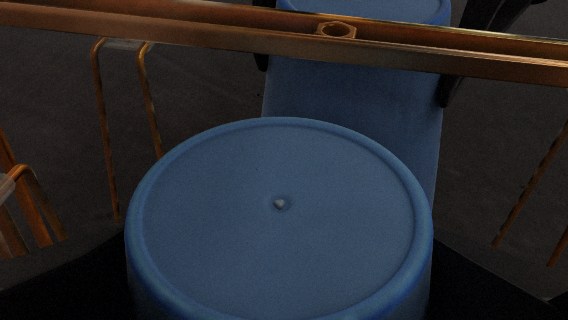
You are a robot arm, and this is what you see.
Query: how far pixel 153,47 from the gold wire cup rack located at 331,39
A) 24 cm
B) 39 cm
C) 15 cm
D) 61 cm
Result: B)
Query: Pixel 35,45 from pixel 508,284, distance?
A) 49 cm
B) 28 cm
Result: A)
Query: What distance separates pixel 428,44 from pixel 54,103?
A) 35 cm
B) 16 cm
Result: A)
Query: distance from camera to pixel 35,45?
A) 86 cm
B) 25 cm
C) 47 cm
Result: C)
